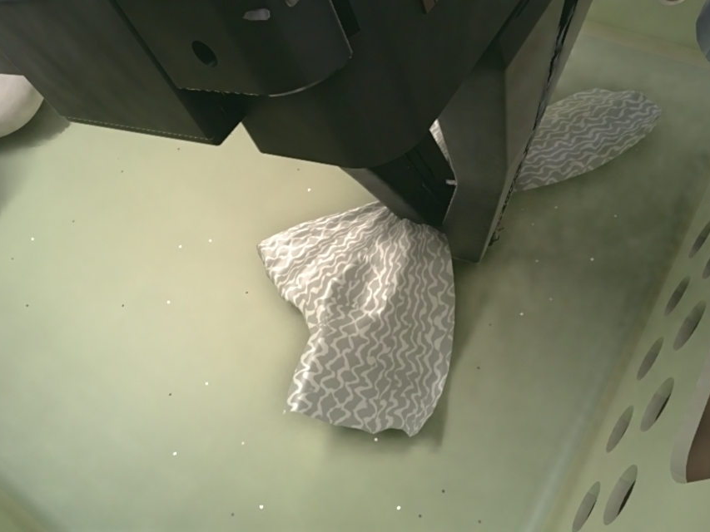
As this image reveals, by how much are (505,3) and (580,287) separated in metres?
0.089

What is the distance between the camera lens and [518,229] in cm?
14.7

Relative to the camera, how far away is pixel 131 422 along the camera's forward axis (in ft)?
0.429

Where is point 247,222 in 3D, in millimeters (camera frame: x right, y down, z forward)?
(-29, -12, 156)

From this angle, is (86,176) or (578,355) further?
(86,176)

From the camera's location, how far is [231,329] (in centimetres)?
14.0

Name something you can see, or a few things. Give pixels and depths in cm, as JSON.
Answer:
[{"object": "ornament", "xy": [361, 371], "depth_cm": 12.3}]

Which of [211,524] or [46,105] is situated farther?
[46,105]

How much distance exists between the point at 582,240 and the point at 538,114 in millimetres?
56

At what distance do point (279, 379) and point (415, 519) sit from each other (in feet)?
0.137

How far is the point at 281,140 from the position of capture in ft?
0.198

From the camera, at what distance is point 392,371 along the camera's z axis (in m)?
0.126

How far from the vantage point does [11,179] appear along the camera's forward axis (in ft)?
0.568

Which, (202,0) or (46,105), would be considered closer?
(202,0)

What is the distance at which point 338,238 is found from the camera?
14.2 centimetres

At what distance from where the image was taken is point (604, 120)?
0.138 metres

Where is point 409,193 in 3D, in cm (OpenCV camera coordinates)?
(1.2, -1.6, 12.9)

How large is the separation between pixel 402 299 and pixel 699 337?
6.0cm
